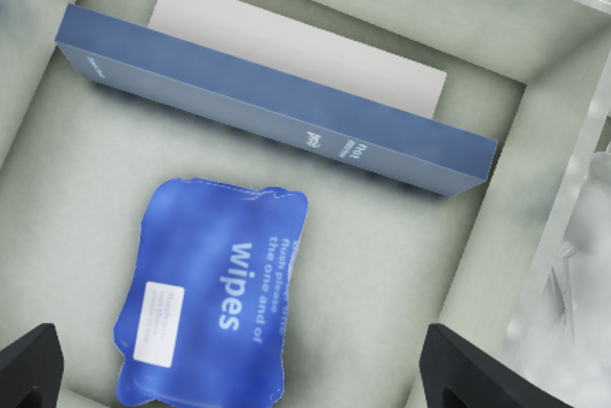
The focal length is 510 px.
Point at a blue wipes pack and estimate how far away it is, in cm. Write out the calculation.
Position in the image: (178, 354)
Opposite edges: (130, 286), (288, 307)
Size in the image = sqrt((288 - 130)**2 + (307 - 286)**2) = 159 px
Real size ~ 7.1 cm
Distance = focal length * real size / size in the image = 510 * 7.1 / 159 = 22.8 cm
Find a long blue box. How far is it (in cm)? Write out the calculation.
Position in the image: (345, 136)
Opposite edges: (56, 34), (487, 173)
Size in the image = sqrt((487 - 56)**2 + (173 - 34)**2) = 453 px
Real size ~ 18.3 cm
Distance = focal length * real size / size in the image = 510 * 18.3 / 453 = 20.6 cm
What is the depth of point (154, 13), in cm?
22.9
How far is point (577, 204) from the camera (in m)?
0.20
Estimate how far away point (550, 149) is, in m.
0.19
